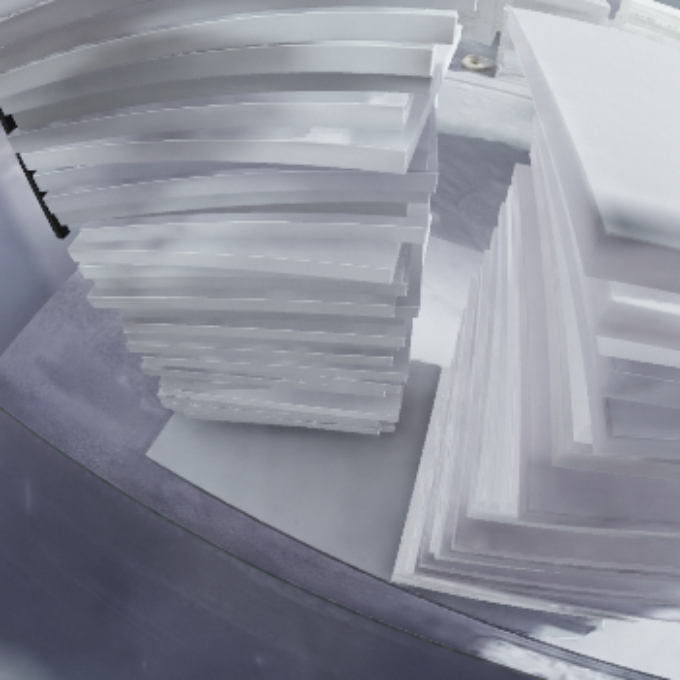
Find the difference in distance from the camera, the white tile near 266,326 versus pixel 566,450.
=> 13.7 cm.
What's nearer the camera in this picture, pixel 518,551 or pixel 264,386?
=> Pixel 518,551.
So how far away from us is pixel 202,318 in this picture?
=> 24.2 cm.
